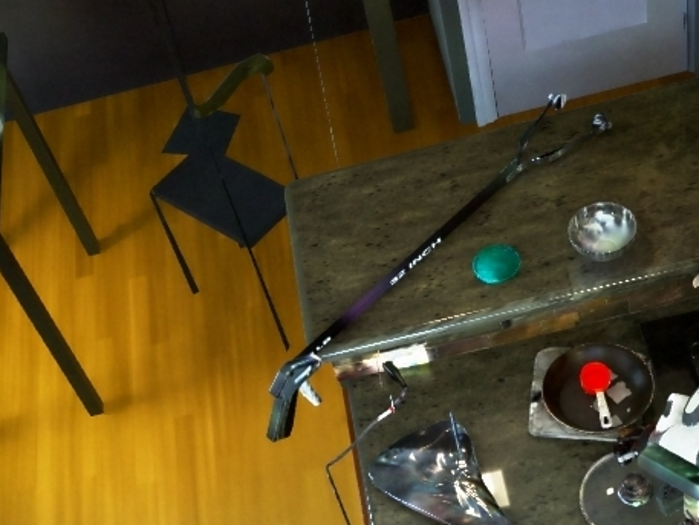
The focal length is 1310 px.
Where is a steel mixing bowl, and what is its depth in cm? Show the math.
Pixel: (588, 233)
Opposite edges: (573, 245), (633, 215)
Span in the image = √((633 − 573)² + (245 − 215)²) = 67 px
Physical span ≈ 11.8 cm
Depth = focal length × physical span ÷ span in the image = 1310 × 11.8 ÷ 67 = 230.7 cm
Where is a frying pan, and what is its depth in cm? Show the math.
Pixel: (575, 415)
Opposite edges: (541, 383), (652, 393)
Span in the image = √((652 − 541)² + (393 − 383)²) = 111 px
Physical span ≈ 20.0 cm
Depth = focal length × physical span ÷ span in the image = 1310 × 20.0 ÷ 111 = 236.0 cm
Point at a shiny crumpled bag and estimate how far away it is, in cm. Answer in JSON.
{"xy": [439, 476], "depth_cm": 236.8}
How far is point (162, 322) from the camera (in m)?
4.018
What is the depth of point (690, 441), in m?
2.012
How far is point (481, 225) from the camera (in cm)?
251.2
